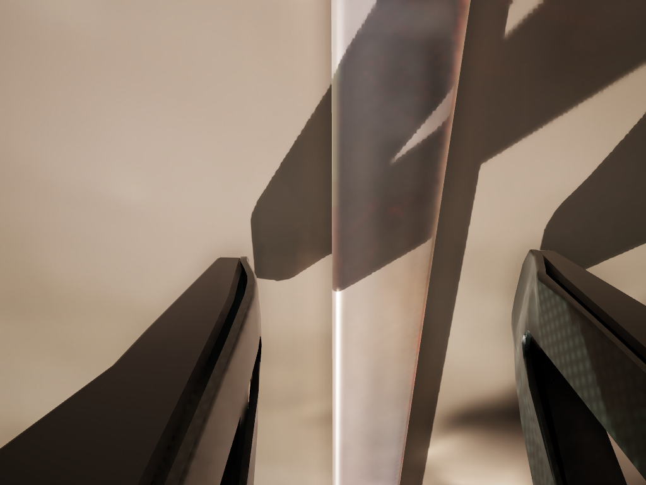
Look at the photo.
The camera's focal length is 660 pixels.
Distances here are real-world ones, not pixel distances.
point (599, 386) to point (563, 341) straight line: 0.4 inches
camera-to-point (609, 451) distance: 3.2 inches
distance from point (390, 162) to point (360, 412): 1.9 inches
3D distance between point (369, 108) and point (396, 285): 1.1 inches
which farther point (360, 412) vs point (599, 386): point (360, 412)
point (390, 162) observed depth: 3.2 inches
sensor-to-point (563, 341) distance: 2.9 inches
